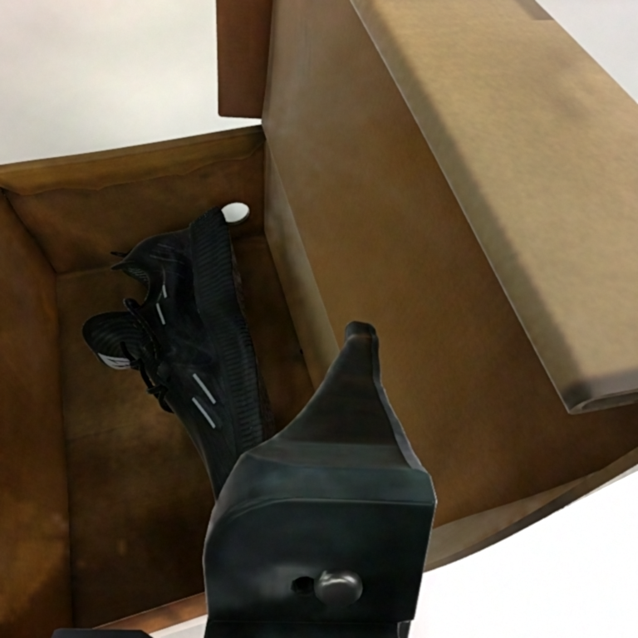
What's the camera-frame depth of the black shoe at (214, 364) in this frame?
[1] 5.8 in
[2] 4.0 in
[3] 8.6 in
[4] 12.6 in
[4]
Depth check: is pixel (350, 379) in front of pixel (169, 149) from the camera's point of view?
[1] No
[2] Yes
[2]
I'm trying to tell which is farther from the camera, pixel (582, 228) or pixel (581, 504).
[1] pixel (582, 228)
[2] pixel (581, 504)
[2]
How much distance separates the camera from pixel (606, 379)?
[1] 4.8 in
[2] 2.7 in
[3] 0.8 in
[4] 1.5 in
[2]
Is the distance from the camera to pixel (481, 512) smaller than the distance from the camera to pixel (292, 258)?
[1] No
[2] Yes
[2]
